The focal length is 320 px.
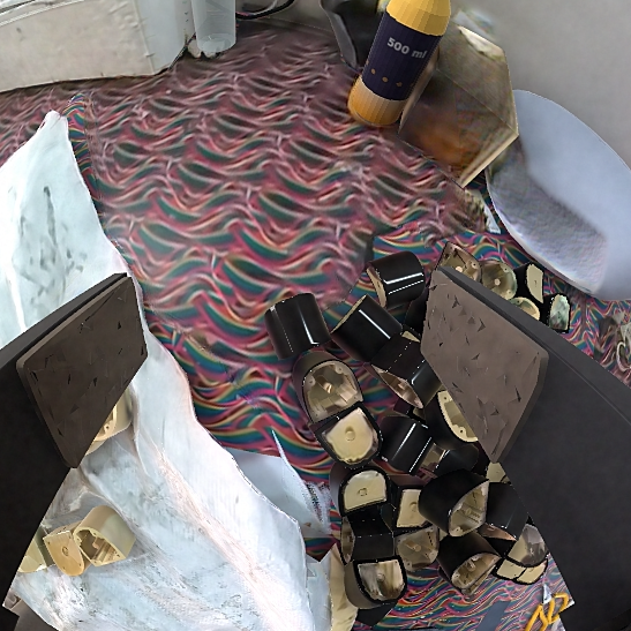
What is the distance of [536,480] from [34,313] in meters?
0.376

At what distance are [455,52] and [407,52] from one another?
0.080 metres

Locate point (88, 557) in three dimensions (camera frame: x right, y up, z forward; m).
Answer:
(-0.211, -0.234, 0.191)

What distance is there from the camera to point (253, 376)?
28.6 cm

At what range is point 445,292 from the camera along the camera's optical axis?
7.4cm

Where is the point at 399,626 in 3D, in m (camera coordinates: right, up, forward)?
(0.112, -0.386, 0.260)

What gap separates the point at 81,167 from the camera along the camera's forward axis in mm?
287

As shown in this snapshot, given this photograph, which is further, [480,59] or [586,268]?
[586,268]

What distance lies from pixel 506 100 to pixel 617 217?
0.642 feet

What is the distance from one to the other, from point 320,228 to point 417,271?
0.107 meters

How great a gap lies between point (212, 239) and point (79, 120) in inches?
11.22

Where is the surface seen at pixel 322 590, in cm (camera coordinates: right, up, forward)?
(1.0, -24.9, 21.9)

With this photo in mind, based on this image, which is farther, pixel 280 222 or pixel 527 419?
pixel 280 222

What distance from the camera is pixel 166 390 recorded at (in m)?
0.244

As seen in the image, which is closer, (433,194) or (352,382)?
(352,382)

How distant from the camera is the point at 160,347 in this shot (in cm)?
25.8

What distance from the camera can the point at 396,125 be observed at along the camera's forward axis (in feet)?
1.191

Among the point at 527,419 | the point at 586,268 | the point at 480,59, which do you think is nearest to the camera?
the point at 527,419

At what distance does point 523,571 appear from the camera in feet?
0.828

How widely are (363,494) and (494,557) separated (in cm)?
15.5

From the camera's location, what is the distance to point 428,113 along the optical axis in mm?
298

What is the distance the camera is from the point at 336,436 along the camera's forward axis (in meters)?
0.256

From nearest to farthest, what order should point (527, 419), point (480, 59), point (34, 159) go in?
point (527, 419)
point (34, 159)
point (480, 59)
